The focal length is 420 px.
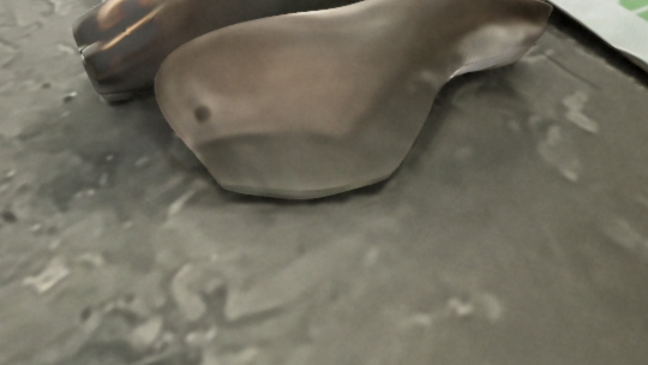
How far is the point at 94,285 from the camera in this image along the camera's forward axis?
0.609 feet

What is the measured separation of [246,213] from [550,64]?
232mm

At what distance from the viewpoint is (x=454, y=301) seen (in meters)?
0.19

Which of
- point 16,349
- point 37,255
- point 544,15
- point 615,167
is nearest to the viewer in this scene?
point 16,349

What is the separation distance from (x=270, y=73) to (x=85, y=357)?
145mm

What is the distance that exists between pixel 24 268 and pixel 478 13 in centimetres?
26.6

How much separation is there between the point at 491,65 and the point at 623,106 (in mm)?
85

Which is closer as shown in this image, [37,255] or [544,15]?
[37,255]

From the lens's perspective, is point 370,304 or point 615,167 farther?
point 615,167

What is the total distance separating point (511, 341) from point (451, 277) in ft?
0.11

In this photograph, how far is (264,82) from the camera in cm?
20.4

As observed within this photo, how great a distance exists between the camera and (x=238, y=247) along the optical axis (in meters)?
0.20

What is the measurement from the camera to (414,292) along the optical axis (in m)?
0.19

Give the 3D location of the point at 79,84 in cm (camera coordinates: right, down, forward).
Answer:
(-15.5, -6.2, 26.7)

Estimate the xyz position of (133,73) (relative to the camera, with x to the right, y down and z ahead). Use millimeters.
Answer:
(-110, -63, 243)

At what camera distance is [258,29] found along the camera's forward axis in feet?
0.68

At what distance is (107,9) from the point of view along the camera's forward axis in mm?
257

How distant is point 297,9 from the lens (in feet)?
0.86

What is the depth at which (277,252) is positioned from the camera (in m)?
0.20

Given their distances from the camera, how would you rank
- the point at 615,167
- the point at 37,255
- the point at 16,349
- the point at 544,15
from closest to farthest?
the point at 16,349 → the point at 37,255 → the point at 615,167 → the point at 544,15

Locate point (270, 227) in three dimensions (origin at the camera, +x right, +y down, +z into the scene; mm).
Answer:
(-26, 22, 206)

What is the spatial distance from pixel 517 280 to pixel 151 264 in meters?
0.17

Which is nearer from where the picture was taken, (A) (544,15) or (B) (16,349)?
(B) (16,349)
